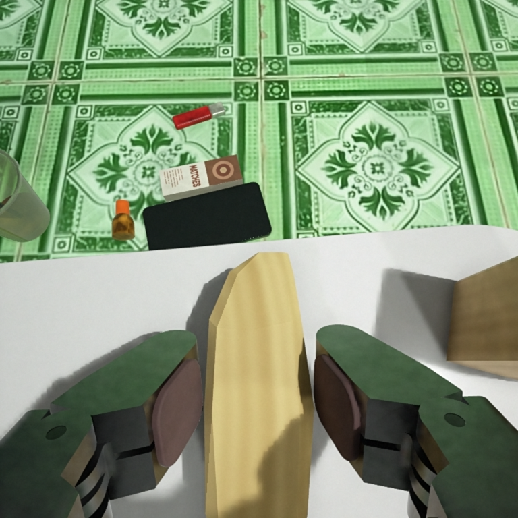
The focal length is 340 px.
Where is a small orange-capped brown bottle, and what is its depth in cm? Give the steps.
Location: (125, 224)
Endpoints: (123, 213), (123, 240)
Span in the image = 240 - 213 = 27 px
Actual span ≈ 4.7 cm
Depth = focal length * actual span / span in the image = 340 * 4.7 / 27 = 59.2 cm
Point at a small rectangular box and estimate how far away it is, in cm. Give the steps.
Location: (204, 179)
Endpoints: (161, 186), (240, 170)
Span in the image = sqrt((240 - 161)^2 + (186 - 170)^2) = 81 px
Actual span ≈ 14.4 cm
Depth = focal length * actual span / span in the image = 340 * 14.4 / 81 = 60.4 cm
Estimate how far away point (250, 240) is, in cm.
58.7
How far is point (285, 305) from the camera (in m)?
0.145
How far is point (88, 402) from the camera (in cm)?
10.3
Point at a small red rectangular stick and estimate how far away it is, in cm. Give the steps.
Location: (195, 117)
Endpoints: (174, 123), (223, 107)
Span in the image = sqrt((223 - 174)^2 + (123 - 107)^2) = 52 px
Actual span ≈ 10.1 cm
Depth = focal length * actual span / span in the image = 340 * 10.1 / 52 = 66.0 cm
